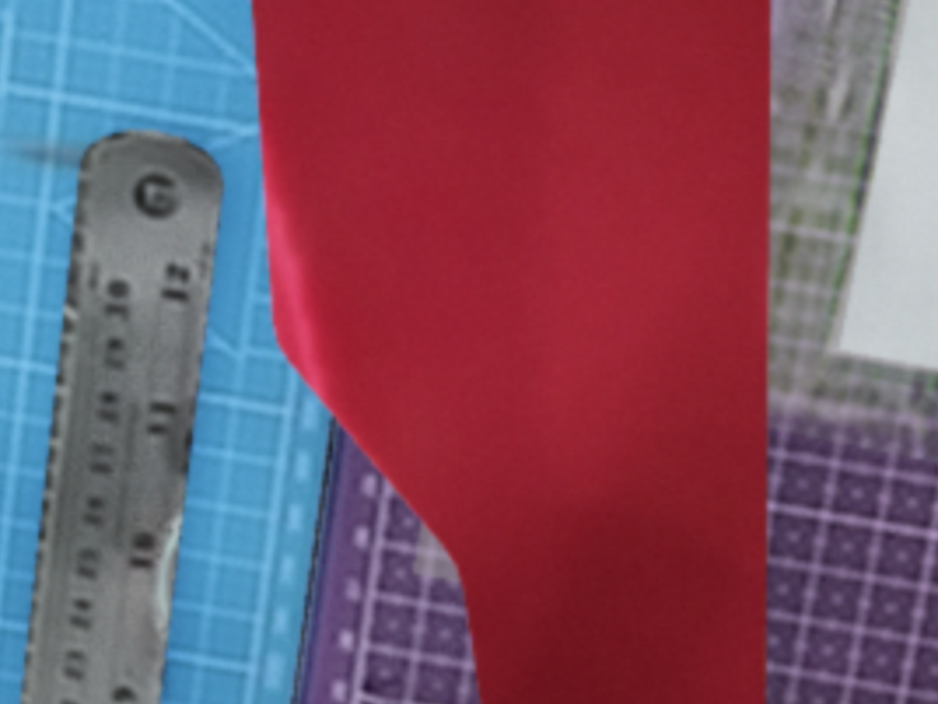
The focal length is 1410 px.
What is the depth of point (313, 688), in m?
0.266
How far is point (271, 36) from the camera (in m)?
0.192
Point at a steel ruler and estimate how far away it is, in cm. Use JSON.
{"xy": [103, 611], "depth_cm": 26.4}
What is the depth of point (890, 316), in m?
0.251
